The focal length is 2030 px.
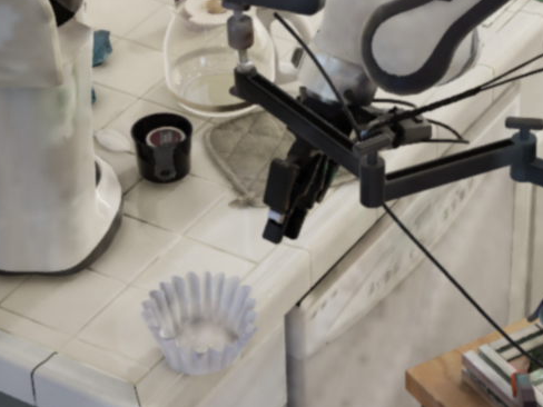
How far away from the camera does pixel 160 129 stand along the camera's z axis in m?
2.574

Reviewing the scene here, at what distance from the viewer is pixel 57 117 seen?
226.8 centimetres

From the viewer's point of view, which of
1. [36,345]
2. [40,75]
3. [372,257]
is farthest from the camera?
[372,257]

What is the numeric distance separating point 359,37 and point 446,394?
0.554 meters

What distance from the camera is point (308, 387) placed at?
2.548 metres

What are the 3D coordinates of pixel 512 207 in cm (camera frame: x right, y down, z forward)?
(35.1, 0.6, 296.0)

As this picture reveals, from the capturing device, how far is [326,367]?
2.576m

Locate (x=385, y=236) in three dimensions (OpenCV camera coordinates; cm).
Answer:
(14.6, 4.2, 259.8)

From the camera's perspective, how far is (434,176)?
1.989 m

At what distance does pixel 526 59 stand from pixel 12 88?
0.888 meters

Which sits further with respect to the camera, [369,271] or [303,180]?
[369,271]

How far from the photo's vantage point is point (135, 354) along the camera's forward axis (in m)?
2.297

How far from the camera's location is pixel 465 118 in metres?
2.722

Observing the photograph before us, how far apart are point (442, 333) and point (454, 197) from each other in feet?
0.747

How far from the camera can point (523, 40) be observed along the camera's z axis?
2.816 metres

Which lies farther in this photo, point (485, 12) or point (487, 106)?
point (487, 106)

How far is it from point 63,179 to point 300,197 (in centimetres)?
27.3

